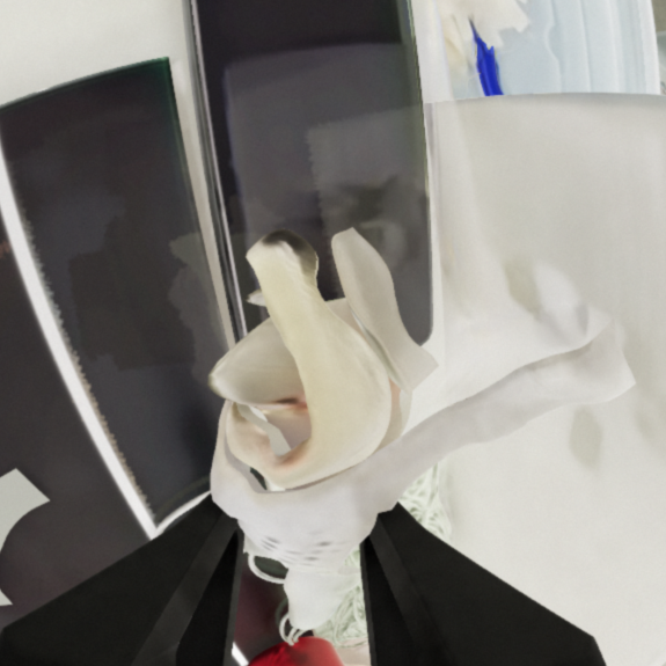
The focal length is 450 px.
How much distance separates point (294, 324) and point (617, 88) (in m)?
0.436

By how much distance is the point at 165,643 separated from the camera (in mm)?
46

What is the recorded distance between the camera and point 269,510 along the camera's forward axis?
7.5cm

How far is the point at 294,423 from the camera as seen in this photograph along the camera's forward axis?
0.318ft

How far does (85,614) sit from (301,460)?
0.141ft

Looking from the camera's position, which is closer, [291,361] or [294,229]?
[291,361]

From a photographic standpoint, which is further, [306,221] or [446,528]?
[446,528]

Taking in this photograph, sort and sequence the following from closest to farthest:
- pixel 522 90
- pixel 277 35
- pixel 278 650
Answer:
1. pixel 277 35
2. pixel 278 650
3. pixel 522 90

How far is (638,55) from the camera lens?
1.014 ft

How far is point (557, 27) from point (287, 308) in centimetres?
37.3

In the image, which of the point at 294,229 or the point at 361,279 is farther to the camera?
the point at 294,229

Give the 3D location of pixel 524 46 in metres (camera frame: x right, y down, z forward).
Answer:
(0.148, -0.222, 0.276)

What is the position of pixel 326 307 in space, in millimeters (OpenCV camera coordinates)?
(-1, -5, 81)

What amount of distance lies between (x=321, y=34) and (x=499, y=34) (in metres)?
0.228

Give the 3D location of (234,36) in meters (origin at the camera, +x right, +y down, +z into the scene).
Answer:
(-0.028, -0.088, 0.110)

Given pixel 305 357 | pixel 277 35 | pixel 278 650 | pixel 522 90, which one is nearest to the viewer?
pixel 305 357

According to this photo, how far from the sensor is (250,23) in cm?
11.0

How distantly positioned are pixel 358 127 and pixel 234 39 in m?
0.048

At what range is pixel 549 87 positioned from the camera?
0.296 meters

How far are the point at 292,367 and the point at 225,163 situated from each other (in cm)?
7.3

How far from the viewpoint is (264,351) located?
8.1 cm

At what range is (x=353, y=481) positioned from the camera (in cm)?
7.0

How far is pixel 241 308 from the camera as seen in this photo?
0.141 meters
